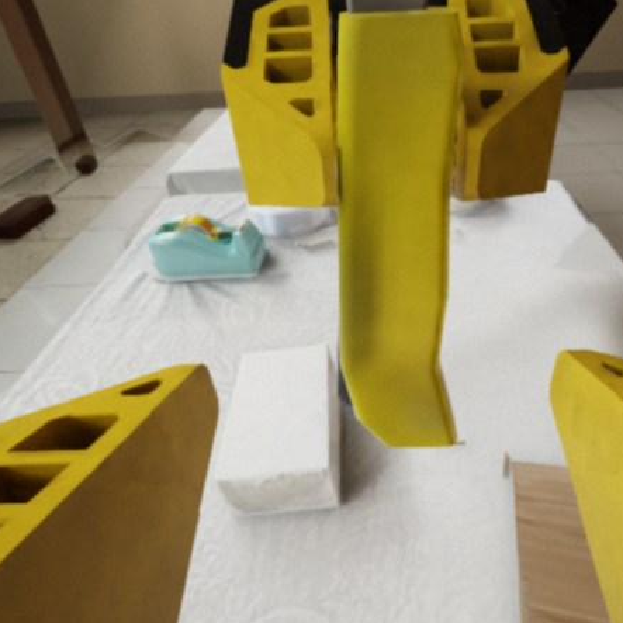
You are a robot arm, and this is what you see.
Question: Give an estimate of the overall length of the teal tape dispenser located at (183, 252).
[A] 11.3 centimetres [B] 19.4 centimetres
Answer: A

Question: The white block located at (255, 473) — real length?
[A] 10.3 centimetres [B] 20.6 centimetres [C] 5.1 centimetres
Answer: A

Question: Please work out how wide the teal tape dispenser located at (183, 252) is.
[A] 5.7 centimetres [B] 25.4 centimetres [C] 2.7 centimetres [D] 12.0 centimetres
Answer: A

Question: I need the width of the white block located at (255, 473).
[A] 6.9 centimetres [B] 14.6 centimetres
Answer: A

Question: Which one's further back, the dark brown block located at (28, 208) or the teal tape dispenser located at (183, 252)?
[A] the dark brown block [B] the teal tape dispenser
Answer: A

